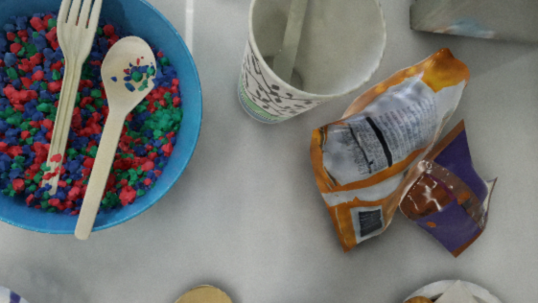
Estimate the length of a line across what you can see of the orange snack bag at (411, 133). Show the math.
Actual size ≈ 13.9 cm
Edges: (323, 199), (461, 96)
Size in the image = sqrt((461 - 323)^2 + (199 - 96)^2) = 172 px
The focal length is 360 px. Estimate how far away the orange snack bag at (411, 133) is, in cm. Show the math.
Depth = focal length * actual size / size in the image = 360 * 13.9 / 172 = 29.1 cm
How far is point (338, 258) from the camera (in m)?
0.331
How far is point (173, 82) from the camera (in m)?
0.270
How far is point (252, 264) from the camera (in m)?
0.317
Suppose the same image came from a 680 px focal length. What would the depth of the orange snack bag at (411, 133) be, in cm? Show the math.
Depth = focal length * actual size / size in the image = 680 * 13.9 / 172 = 55.0 cm
